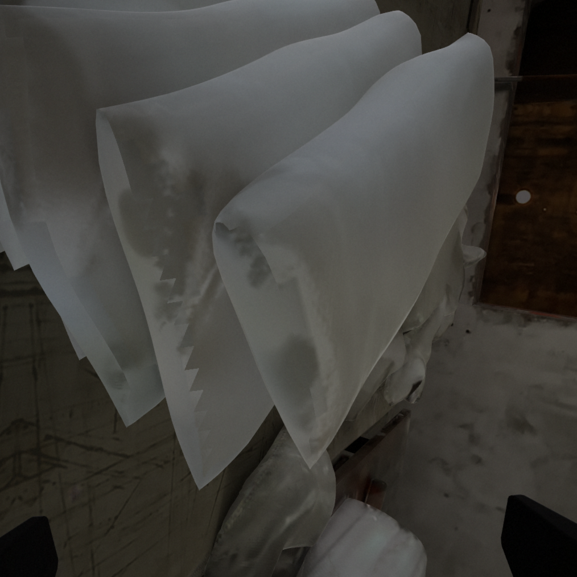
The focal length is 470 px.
Query: Distance of point column 303, row 156 from the lens in cm?
Result: ~18.2 cm
Query: I want to know how far the crumpled translucent plastic bag @ column 262, row 533 is from the camera. In cm, please.
Result: ~57.8 cm
Query: Estimate depth: point column 553, row 343. In cm, please.
Result: ~168.1 cm
Query: Seen from the camera, which is farther off, point column 413, row 96 or point column 287, row 383?
Result: point column 413, row 96
Query: please estimate depth for point column 444, row 425
In cm, please.
Result: ~187.1 cm
Query: What's the camera-distance offset of point column 439, row 306 beyond point column 215, row 17 in cm?
Result: ~97.5 cm
Query: Please compute the straight-line distance between the crumpled translucent plastic bag @ column 262, row 533 and point column 287, row 383. In cm, please.
Result: ~48.6 cm
Query: need distance point column 444, row 425 to point column 413, row 96
In cm, please.
Result: ~181.7 cm
